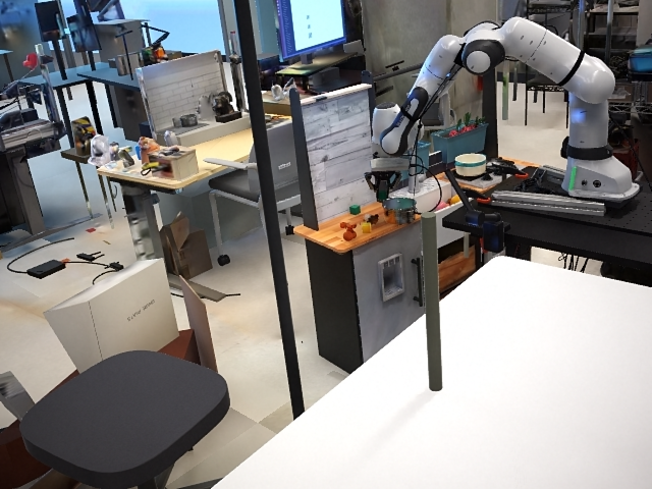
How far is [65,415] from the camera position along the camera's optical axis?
188.3 centimetres

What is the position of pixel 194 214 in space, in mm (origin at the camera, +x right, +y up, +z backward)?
(-723, 165, -3889)

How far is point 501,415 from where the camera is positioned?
4.358 ft

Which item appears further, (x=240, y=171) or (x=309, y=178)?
(x=240, y=171)

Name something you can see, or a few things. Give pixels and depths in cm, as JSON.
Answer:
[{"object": "white pot", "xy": [471, 169], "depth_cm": 286.9}, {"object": "steel pot", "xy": [392, 206], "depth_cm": 267.7}]

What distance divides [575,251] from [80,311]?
1.566 meters

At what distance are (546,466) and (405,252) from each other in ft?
4.916

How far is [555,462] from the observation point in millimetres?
1203

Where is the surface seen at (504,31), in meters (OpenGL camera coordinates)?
(0.514, 0.614, -2.040)

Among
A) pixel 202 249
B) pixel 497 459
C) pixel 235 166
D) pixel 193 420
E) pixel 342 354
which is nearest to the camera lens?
pixel 497 459

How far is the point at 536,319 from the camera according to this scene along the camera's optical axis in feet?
5.328

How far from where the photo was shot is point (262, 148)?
1329 mm

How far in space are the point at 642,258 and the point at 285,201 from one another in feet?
6.082

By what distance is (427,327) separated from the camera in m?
1.362

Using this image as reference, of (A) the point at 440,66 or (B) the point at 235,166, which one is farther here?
(B) the point at 235,166

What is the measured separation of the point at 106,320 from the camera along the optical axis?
2.419 meters

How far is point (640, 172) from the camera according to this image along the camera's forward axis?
3.700m

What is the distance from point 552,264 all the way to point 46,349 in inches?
94.04
